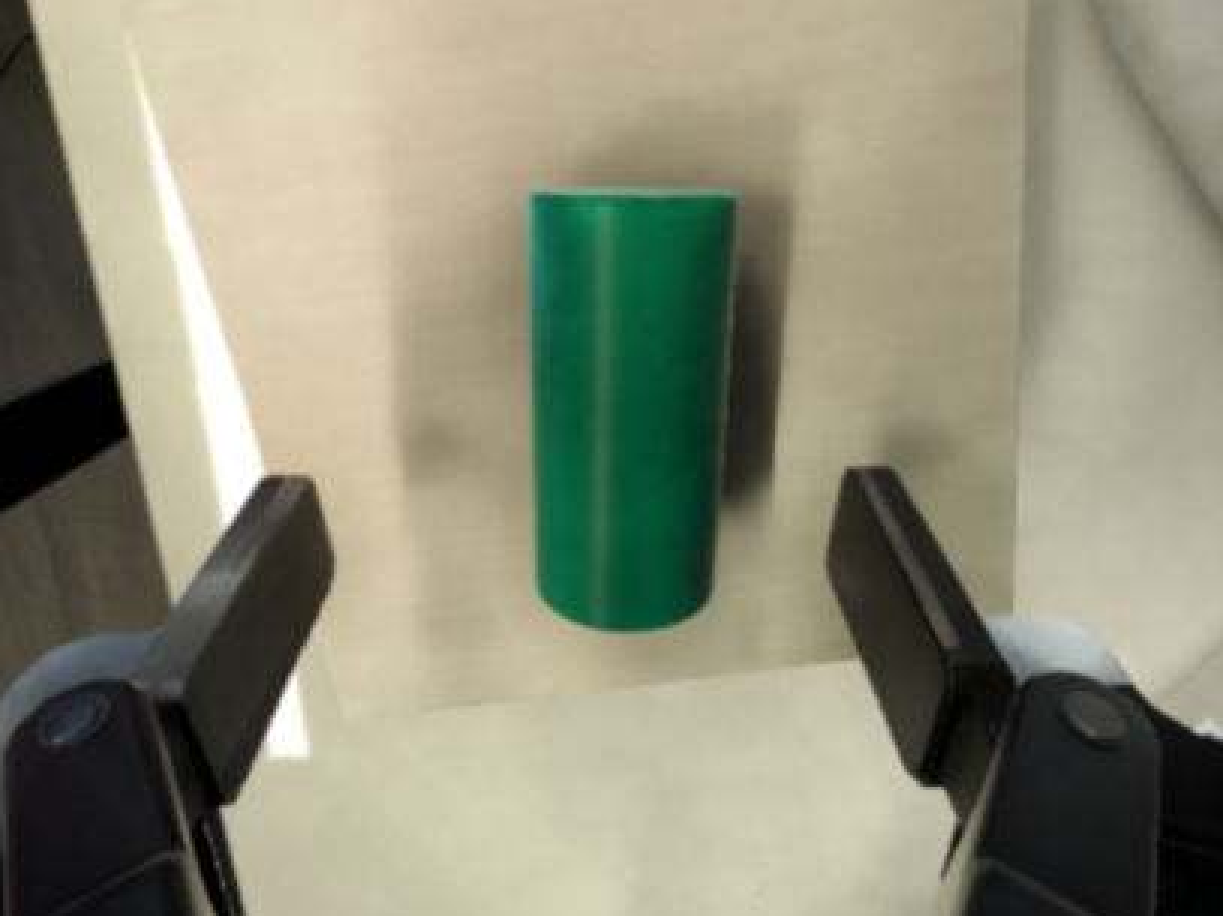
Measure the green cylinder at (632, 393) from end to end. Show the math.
Actual size ≈ 6.1 cm
Endpoints: (632, 189), (632, 630)
Apparent size = 630 − 189 = 441 px
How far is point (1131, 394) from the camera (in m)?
0.193
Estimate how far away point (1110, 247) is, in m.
0.181
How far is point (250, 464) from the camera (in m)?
0.200
